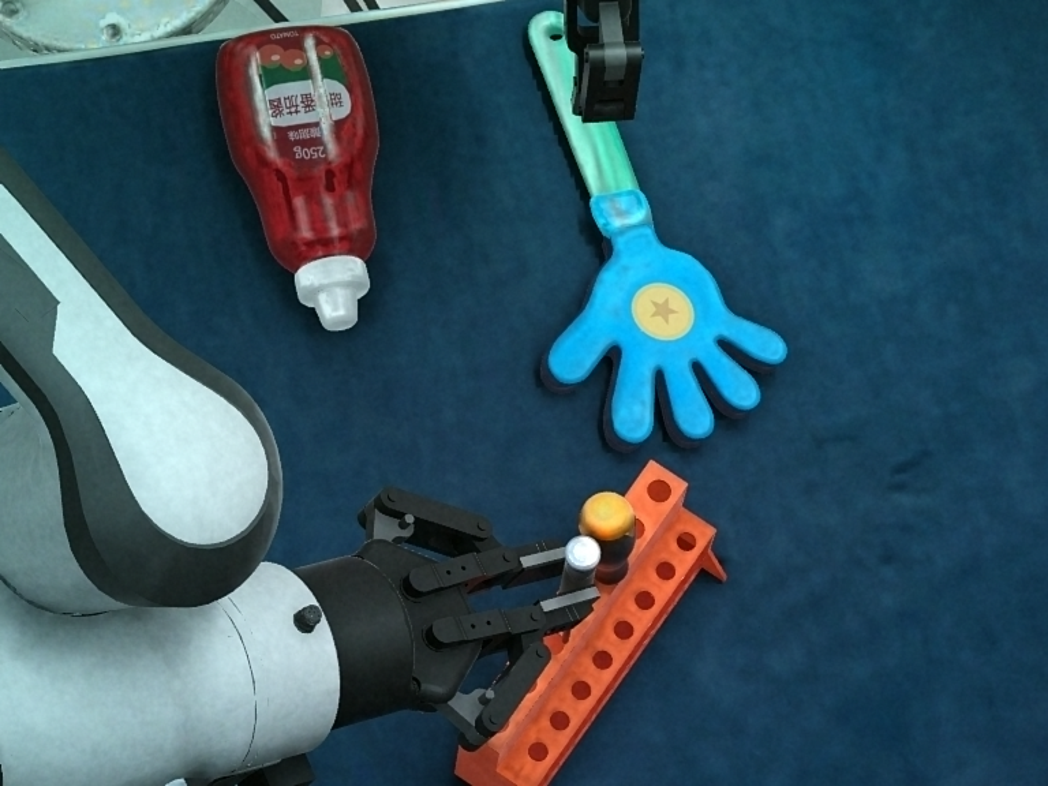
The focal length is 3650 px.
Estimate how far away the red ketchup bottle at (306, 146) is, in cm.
206.1
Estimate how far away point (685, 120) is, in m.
2.09
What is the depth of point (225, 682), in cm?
157.3
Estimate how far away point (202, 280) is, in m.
2.04
